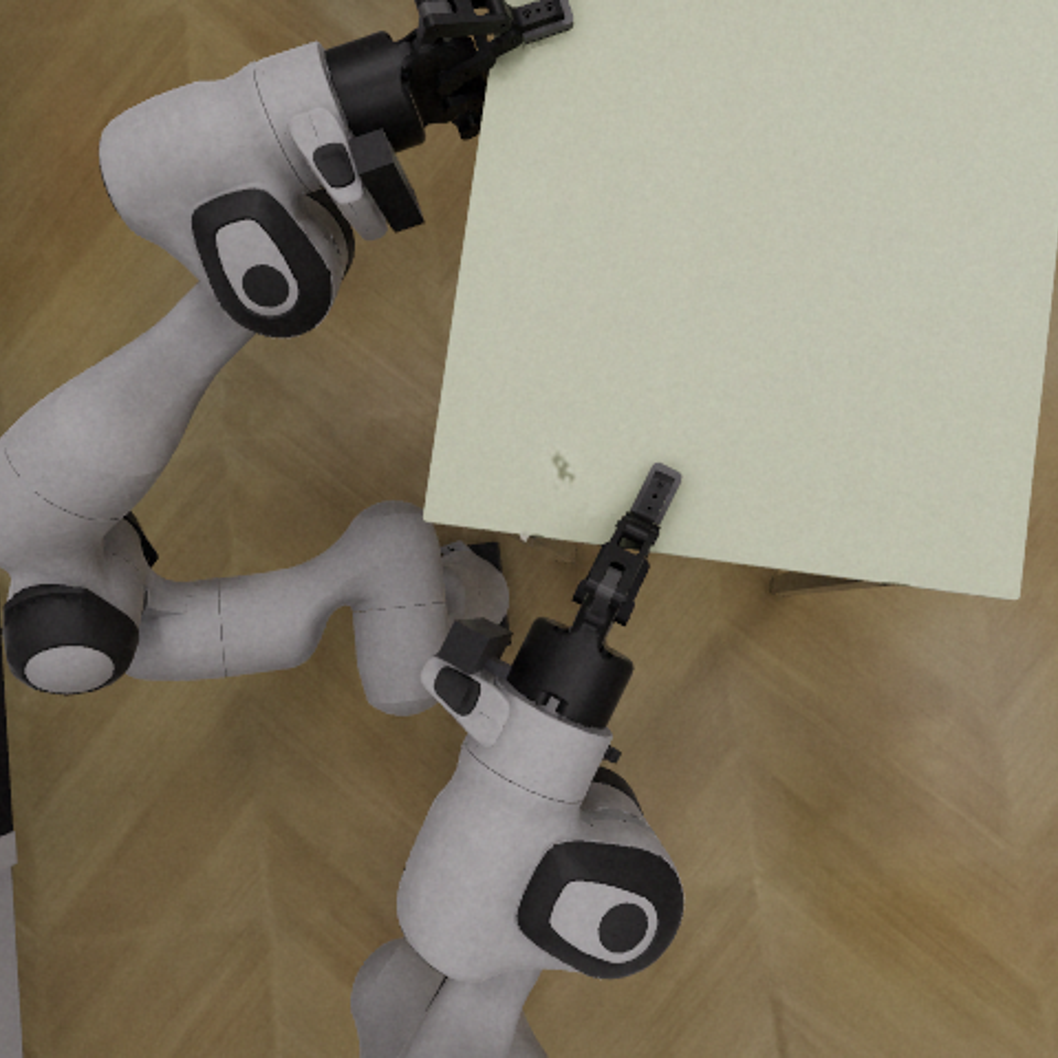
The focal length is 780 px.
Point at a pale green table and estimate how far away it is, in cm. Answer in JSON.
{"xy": [812, 402], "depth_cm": 52.0}
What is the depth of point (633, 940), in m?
0.48
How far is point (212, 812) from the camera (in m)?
1.31
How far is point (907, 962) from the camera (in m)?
1.21
